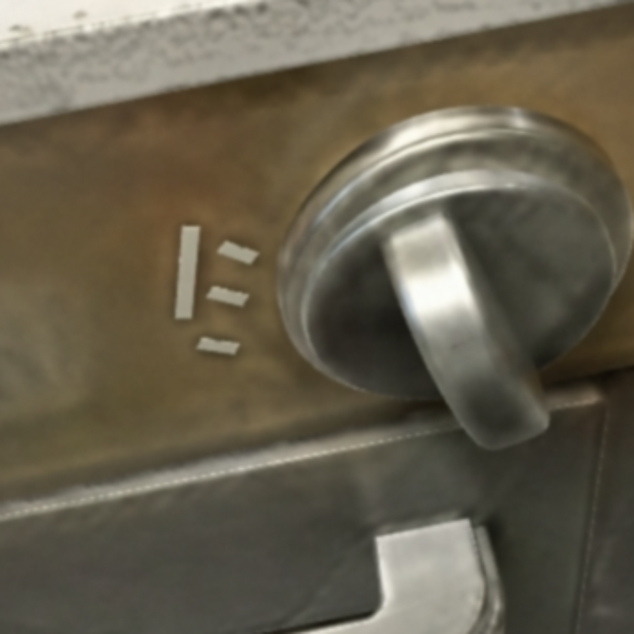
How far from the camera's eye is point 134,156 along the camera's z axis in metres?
0.15

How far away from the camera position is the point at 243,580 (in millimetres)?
240

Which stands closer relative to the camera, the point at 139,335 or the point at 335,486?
the point at 139,335

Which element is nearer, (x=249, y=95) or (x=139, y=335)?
(x=249, y=95)

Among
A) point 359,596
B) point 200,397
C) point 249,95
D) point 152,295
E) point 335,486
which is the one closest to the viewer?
point 249,95

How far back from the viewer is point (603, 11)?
0.15 m

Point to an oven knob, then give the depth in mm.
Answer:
[454,306], 148 mm

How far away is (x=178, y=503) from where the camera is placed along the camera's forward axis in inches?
8.45

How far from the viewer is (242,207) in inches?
6.52

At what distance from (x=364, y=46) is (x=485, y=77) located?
0.02 metres

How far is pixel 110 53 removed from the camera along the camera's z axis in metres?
0.14

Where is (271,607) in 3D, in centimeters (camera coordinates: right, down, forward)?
(-1.0, 6.6, 25.1)

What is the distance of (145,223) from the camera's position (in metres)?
0.17

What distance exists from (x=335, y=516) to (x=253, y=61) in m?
0.11

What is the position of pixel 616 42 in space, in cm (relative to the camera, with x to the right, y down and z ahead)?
(4.2, -3.9, 15.5)

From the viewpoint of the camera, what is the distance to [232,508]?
0.718ft
